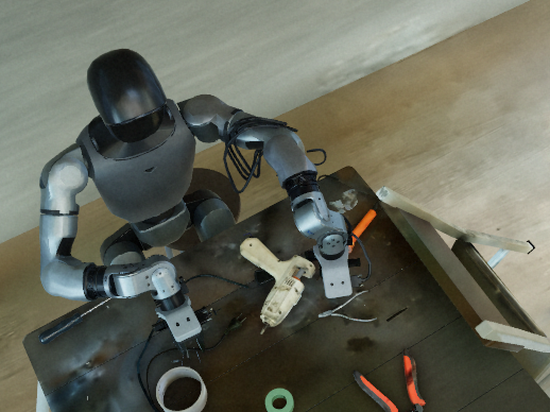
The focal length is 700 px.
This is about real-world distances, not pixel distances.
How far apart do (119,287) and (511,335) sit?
2.277 feet

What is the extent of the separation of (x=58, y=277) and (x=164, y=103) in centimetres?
37.1

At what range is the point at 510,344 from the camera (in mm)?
1255

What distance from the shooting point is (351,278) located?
126.8 centimetres

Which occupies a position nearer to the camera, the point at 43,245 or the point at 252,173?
the point at 43,245

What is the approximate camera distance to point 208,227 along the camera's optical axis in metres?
1.67

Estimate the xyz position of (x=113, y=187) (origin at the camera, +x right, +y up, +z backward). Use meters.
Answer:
(-0.302, 0.035, -1.306)

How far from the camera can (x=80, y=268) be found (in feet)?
4.06

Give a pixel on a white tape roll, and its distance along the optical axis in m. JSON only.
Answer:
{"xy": [168, 376], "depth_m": 1.293}

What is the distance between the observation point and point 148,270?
1.22 meters

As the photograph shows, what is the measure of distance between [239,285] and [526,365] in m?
0.70

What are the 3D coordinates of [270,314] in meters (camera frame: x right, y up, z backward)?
(-0.009, -0.211, -1.343)

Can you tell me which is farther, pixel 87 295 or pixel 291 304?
pixel 291 304

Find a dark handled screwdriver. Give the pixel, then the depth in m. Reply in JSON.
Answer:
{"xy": [63, 325], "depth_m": 1.388}

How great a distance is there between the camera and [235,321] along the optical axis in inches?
53.94

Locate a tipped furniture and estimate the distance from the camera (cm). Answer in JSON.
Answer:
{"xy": [464, 278], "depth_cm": 135.2}

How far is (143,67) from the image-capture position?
3.707ft

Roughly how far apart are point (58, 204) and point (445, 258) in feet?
2.41

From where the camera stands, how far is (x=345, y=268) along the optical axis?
126.4cm

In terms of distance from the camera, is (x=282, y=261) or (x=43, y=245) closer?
(x=43, y=245)
